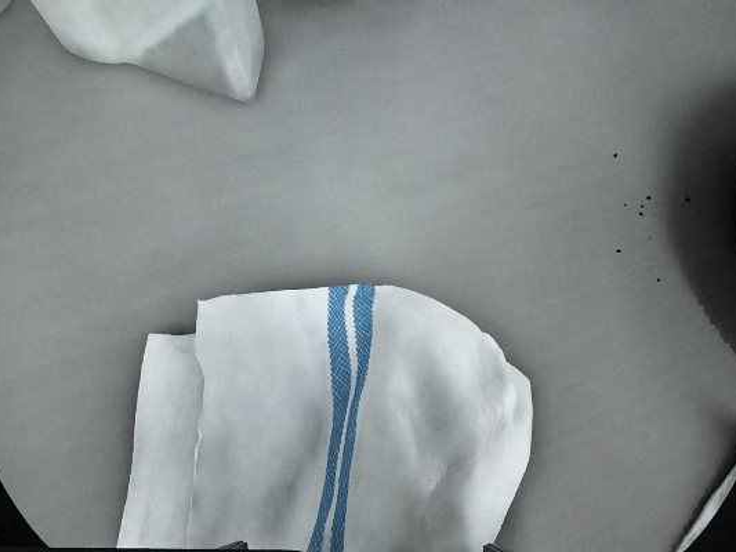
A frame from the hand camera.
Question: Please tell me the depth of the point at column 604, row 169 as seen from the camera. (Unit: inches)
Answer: That's 12 in.

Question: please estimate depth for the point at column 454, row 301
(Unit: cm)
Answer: Depth: 26 cm.

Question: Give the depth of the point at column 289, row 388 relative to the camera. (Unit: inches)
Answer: The camera is 8 in from the point at column 289, row 388.

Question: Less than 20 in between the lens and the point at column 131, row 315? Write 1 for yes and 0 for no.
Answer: 1

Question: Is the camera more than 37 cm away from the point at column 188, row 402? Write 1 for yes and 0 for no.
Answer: 0

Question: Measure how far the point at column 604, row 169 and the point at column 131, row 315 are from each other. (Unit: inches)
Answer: It's about 12 in.

